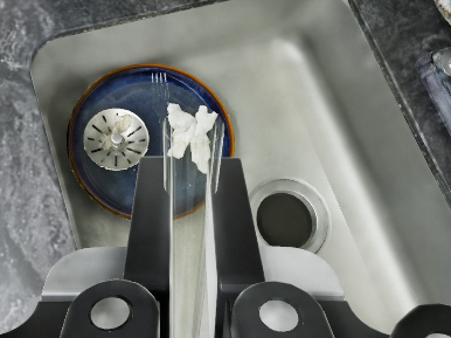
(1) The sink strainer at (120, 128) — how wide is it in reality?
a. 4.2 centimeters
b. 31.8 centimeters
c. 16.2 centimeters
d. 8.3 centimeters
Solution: d. 8.3 centimeters
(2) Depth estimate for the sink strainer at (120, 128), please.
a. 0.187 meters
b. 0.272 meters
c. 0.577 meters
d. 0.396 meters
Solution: c. 0.577 meters
